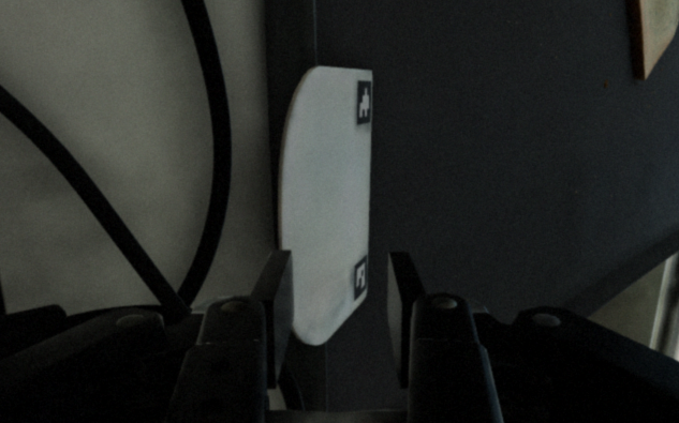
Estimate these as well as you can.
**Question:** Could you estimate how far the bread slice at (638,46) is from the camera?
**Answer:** About 45.4cm

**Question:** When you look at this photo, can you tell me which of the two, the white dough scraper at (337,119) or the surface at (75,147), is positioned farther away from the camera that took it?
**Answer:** The white dough scraper at (337,119)

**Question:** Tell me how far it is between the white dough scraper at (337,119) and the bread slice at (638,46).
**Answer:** About 38.2cm

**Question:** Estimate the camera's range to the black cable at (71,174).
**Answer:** About 14.4cm

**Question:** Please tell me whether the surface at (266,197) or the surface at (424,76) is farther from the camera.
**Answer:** The surface at (424,76)

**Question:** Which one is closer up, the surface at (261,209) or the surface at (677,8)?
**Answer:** The surface at (261,209)

